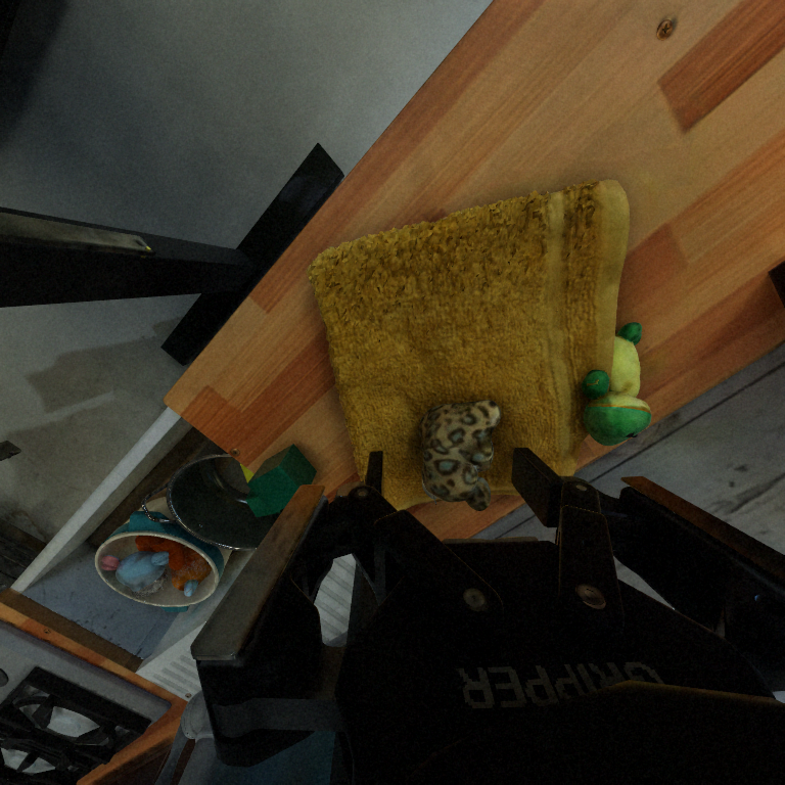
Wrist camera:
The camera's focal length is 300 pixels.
pointing at the spot at pixel (767,109): required horizontal and vertical move
154 millimetres to the right; 176 millimetres up

Fingertips: closer than 200 millimetres to the blue plush toy at pixel (130,573)? Yes or no?
no

Lateral offset direction of the green cube at pixel (279,487) relative to the TCP: left or right?
left

The spot at pixel (516,193) within 270 millimetres of the fingers' ends? Yes or no?
yes

From the fingertips, how far forward (along the gripper axis) is the green cube at pixel (279,487)?
around 27 millimetres

After going 9 millimetres forward, am I still short of the spot at pixel (767,109)? Yes or no?
yes

